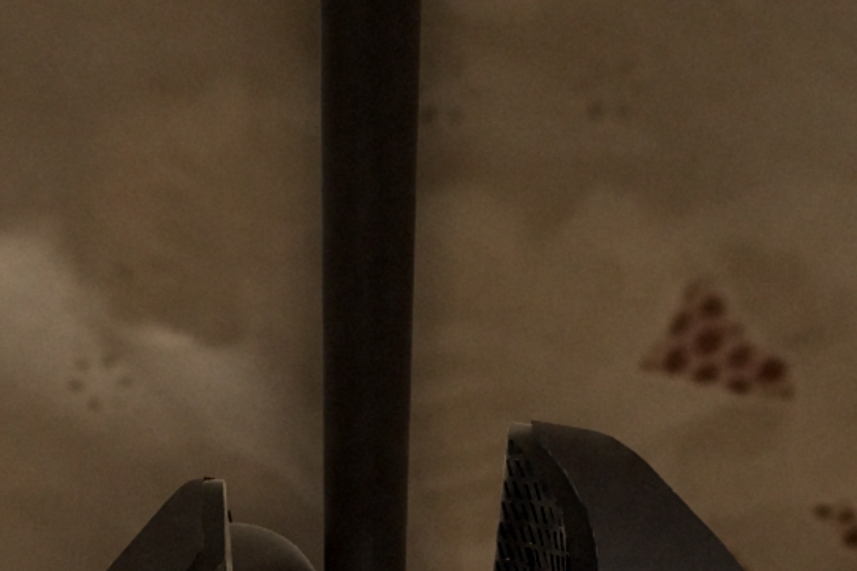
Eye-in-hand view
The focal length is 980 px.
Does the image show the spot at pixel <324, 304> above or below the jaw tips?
Above
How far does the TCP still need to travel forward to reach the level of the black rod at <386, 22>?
About 3.0 cm
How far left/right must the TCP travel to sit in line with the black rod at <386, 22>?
0.3 cm to the right
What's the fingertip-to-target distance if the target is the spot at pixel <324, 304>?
About 2.9 cm
